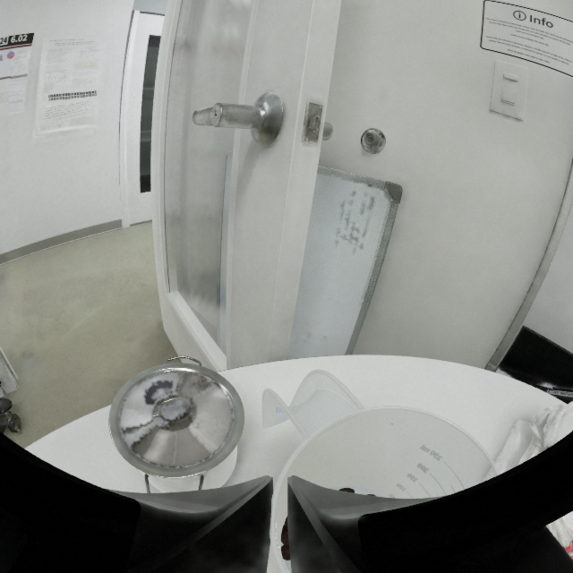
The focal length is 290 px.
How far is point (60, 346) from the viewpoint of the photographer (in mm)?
1121

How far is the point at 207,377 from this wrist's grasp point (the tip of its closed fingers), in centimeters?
14.4

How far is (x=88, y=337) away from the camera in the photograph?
4.034ft

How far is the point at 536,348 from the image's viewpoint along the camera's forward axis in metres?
0.43

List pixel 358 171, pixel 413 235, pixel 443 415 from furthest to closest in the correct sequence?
pixel 358 171, pixel 413 235, pixel 443 415

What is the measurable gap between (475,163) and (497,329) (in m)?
0.35

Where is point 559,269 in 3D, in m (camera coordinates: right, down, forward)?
(0.524, -0.034, 0.369)

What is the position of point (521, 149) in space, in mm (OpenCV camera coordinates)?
(442, -259, 362)

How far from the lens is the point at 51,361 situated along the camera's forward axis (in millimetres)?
1029

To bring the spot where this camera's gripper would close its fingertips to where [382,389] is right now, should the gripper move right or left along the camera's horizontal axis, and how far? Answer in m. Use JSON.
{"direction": "right", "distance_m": 0.112}

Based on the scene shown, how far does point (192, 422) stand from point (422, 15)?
78.8cm

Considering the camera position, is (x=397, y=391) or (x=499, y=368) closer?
(x=397, y=391)

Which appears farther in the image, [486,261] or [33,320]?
[33,320]

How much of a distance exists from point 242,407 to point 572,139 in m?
0.67

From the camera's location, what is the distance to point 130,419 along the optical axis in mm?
162

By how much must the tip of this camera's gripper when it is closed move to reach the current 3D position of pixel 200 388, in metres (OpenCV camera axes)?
(-0.062, 0.011, 0.121)

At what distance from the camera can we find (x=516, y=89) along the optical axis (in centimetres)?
31.5

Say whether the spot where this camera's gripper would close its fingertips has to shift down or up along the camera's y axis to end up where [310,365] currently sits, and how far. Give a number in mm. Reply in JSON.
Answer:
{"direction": "down", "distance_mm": 28}

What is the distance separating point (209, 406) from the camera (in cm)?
18.4

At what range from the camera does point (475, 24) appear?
0.997 ft

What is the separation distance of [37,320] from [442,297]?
195.6 cm

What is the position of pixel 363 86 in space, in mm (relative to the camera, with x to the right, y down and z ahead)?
(179, -463, 529)

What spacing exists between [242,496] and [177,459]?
5.76 inches

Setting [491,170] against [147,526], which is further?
[491,170]

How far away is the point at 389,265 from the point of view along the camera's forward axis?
648mm

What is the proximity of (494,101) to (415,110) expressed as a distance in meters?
0.17

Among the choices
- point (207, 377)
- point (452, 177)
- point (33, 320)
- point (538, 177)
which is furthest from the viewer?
point (33, 320)
